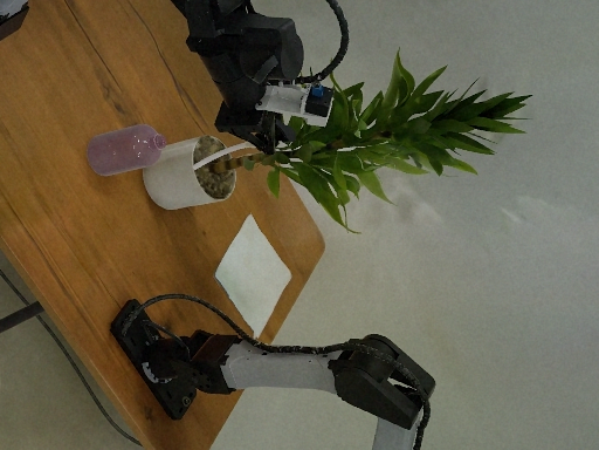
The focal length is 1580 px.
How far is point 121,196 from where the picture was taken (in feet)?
8.05

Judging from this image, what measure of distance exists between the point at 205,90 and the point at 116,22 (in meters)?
0.22

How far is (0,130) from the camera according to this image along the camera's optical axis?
2.27 metres

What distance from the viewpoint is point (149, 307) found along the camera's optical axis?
2466 millimetres

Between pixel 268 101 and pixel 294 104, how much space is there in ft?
0.11

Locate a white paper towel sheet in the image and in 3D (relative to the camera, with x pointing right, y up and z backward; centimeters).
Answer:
[252,277], at (-8.0, -8.8, -268.1)

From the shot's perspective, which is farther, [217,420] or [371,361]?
[217,420]

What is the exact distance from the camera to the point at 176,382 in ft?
8.09

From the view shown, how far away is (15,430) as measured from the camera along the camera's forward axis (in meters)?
3.18

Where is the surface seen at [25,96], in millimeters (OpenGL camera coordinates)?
(-402, 188, -2319)

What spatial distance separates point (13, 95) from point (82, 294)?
311 millimetres

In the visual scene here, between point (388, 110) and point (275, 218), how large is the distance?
1.794 ft

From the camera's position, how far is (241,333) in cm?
236.6

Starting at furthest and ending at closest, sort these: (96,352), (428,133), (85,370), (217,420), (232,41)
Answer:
(85,370)
(217,420)
(96,352)
(428,133)
(232,41)

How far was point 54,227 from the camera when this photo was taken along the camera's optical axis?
2327mm

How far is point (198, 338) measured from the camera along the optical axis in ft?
7.91

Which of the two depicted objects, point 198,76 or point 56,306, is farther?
point 198,76

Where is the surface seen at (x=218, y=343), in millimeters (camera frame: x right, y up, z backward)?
(-122, -178, -2369)

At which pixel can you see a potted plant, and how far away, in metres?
(419, 142), 2.243 metres

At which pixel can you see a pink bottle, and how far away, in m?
(111, 154), 2.369 m
